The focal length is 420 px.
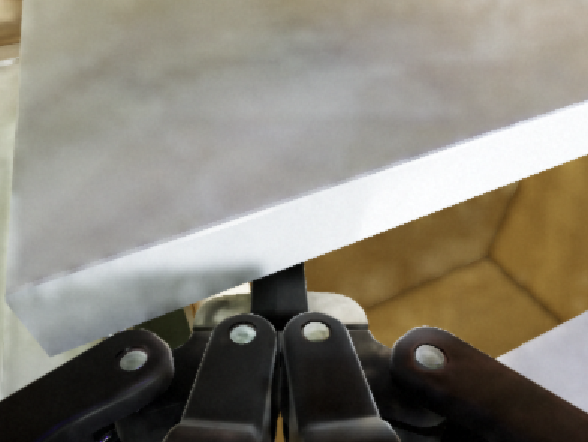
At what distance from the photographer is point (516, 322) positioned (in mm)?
670

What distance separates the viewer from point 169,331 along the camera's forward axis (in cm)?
23.7

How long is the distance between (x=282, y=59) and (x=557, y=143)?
0.081m

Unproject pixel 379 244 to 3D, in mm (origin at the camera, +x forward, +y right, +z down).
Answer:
(591, 116, 32)

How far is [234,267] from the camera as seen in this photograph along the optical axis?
0.280 feet

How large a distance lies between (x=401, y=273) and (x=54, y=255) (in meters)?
0.640

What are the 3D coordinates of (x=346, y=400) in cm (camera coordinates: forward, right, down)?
(6.2, 0.7, 2.6)

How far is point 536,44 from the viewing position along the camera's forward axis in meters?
0.133

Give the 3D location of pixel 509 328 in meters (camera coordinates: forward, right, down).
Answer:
(0.662, 0.328, 0.164)

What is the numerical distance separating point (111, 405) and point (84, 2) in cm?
19.0

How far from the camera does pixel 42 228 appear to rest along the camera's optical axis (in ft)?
0.250

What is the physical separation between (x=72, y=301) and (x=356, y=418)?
51 mm

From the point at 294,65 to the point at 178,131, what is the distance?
0.153 feet

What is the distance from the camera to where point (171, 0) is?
0.181m

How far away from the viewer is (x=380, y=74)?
0.121 metres

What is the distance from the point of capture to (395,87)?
114mm

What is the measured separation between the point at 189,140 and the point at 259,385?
0.059m

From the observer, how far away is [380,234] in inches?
22.68
